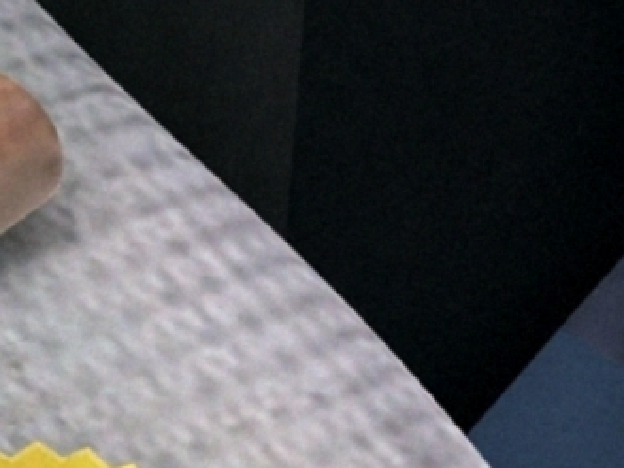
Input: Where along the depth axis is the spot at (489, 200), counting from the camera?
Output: 1153 millimetres
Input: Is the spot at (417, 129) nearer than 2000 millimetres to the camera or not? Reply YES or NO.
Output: YES
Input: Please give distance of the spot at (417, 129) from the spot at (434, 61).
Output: 18 millimetres
